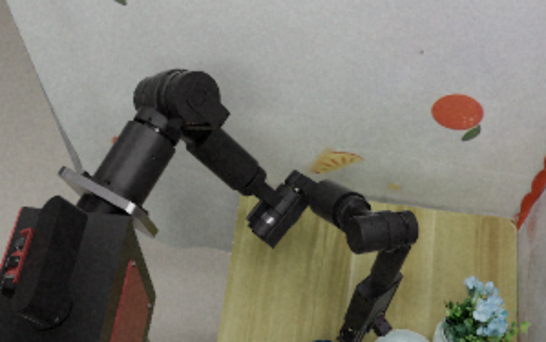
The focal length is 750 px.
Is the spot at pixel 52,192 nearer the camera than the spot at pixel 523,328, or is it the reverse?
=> The spot at pixel 523,328, I think.
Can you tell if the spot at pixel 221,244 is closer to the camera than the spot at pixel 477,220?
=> nope
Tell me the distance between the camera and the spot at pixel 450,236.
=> I'd estimate 5.5 ft.
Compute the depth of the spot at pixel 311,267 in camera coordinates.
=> 5.4 ft, roughly.
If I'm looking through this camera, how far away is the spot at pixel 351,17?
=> Somewhere near 4.2 ft.
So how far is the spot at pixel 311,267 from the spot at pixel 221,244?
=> It's about 1.6 ft.
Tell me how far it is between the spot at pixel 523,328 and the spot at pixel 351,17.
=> Roughly 2.1 ft in a straight line.
